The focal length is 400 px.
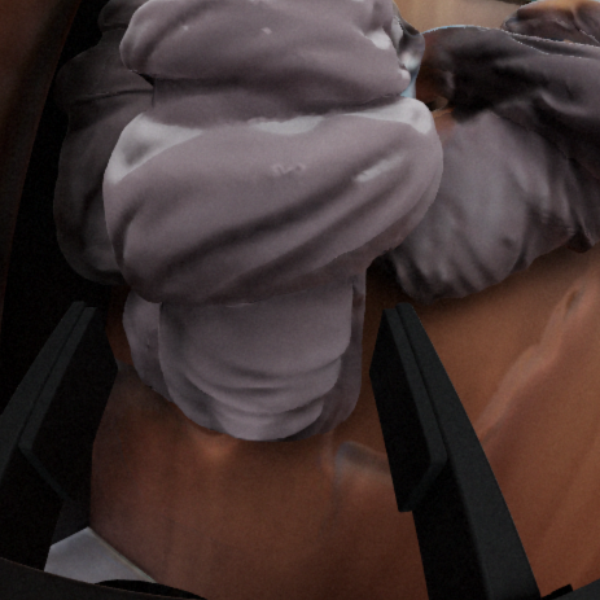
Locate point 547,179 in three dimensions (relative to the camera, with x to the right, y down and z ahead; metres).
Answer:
(0.058, -0.027, 0.077)

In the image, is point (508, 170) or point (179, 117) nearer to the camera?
point (179, 117)

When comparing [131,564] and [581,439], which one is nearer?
[581,439]

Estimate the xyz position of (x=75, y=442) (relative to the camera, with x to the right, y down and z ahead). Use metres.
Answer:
(-0.047, 0.031, 0.072)

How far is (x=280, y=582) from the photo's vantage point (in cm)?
14.6

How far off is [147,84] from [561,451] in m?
0.173

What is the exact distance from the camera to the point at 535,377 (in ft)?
0.344

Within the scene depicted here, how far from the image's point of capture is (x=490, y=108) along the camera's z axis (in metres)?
0.082

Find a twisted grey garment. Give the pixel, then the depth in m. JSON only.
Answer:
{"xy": [237, 213], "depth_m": 0.047}

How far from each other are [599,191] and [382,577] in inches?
5.77

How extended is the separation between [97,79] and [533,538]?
0.206 m

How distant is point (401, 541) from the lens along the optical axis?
12.4cm

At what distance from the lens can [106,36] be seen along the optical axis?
11.0 centimetres

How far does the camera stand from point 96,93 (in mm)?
99

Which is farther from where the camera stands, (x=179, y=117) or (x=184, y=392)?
(x=184, y=392)

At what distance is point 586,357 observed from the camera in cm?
9.8

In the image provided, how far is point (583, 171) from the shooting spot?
0.072m

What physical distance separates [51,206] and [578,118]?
0.546ft
